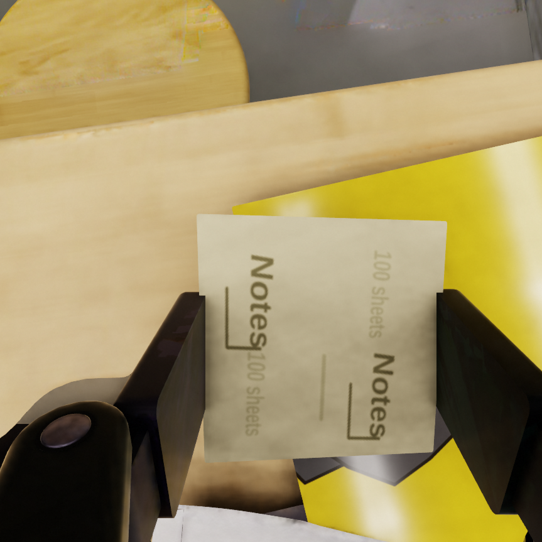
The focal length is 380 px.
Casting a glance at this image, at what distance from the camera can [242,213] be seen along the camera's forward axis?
0.134m

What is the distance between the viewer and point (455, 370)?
0.226 feet

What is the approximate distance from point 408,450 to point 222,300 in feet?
0.163

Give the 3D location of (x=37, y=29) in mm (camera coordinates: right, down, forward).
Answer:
(-283, -294, 476)

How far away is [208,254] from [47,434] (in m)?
0.045

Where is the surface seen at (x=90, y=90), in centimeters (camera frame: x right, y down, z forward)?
(-21.7, -21.9, 47.1)

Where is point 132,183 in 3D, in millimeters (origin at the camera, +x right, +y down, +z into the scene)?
(-54, -34, 150)

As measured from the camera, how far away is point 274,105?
149mm

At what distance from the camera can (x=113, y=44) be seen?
0.472 meters

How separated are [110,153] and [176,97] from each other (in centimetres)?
36.0

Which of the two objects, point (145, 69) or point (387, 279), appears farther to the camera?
point (145, 69)

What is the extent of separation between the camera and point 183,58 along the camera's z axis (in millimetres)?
469

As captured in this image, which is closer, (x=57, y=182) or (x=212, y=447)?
(x=212, y=447)

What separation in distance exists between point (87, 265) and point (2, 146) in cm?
5.7

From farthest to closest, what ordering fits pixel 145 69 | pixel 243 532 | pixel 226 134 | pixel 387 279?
1. pixel 145 69
2. pixel 226 134
3. pixel 243 532
4. pixel 387 279

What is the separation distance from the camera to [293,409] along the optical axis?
79mm

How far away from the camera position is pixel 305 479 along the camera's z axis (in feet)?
0.425

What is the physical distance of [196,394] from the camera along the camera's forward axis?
2.81 inches

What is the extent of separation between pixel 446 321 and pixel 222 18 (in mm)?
518

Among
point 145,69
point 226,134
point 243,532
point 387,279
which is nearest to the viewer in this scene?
point 387,279

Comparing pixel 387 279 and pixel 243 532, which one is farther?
pixel 243 532

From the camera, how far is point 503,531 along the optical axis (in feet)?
0.413

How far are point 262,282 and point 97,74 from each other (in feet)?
1.658
